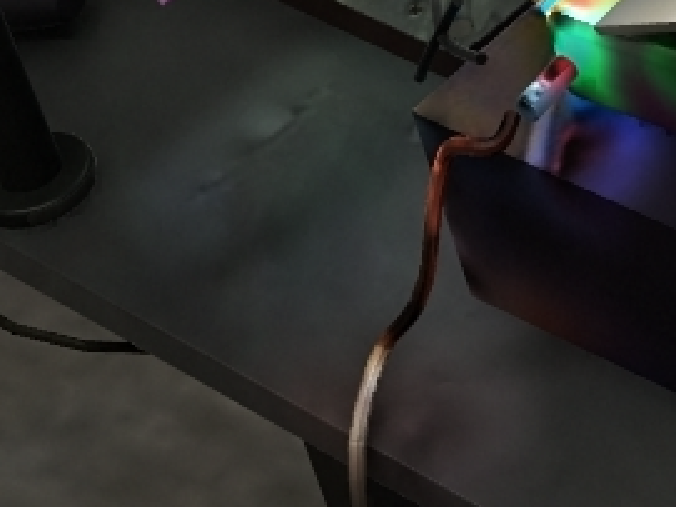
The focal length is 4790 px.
The point at (46,460) — depth?
9.8 ft
what depth is the point at (482,340) at
5.8 ft
Not the pixel distance, the real one: how far is the point at (502,415) from the point at (46,460)?
4.2 ft
For this image, determine the depth of the point at (160,265).
6.1 ft
What depth does the camera see the point at (58,438) at?
9.9 ft
